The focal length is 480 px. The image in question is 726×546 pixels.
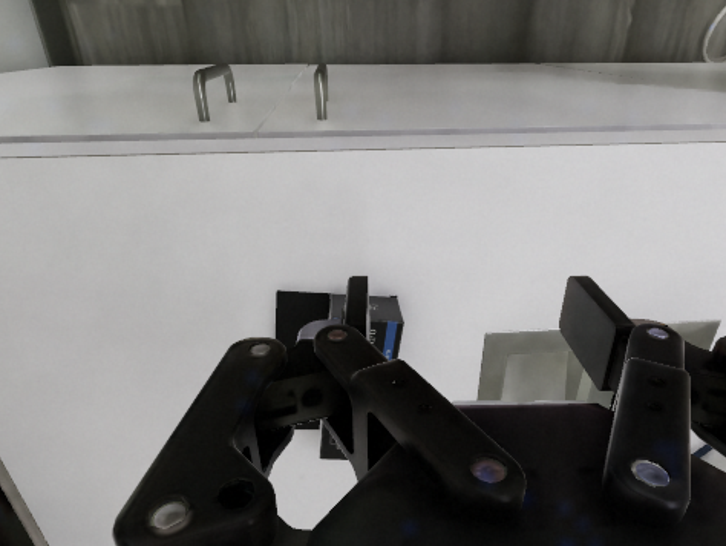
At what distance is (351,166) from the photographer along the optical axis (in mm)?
256

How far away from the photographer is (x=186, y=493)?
0.07m

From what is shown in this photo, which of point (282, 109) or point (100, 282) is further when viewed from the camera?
point (282, 109)

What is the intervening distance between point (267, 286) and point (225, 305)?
0.03 meters

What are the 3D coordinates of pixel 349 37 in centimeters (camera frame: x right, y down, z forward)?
(-2.4, -47.7, 101.9)

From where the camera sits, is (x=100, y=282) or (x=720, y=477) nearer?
(x=720, y=477)

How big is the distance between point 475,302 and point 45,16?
3.295 ft

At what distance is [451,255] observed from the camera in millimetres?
281

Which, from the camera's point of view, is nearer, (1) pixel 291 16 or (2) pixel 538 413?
(2) pixel 538 413

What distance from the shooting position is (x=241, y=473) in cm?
7.9

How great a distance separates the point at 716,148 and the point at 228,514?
1.008 feet

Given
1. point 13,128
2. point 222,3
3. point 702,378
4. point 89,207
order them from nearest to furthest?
1. point 702,378
2. point 89,207
3. point 13,128
4. point 222,3

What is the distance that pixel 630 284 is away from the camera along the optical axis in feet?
0.97

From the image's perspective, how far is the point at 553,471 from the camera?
0.260 feet

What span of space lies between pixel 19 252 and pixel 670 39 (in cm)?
125.6

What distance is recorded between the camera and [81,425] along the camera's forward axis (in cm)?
32.0

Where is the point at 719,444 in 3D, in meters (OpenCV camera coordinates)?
(0.089, 0.043, 0.112)

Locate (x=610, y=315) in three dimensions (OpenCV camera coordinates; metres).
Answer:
(0.070, 0.012, 0.130)

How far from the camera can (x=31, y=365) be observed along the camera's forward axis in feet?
0.98

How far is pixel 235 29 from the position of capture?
3.298ft

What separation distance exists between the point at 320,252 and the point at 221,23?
902 millimetres

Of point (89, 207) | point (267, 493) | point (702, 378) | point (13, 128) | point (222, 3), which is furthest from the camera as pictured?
point (222, 3)

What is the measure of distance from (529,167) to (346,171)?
0.10 metres
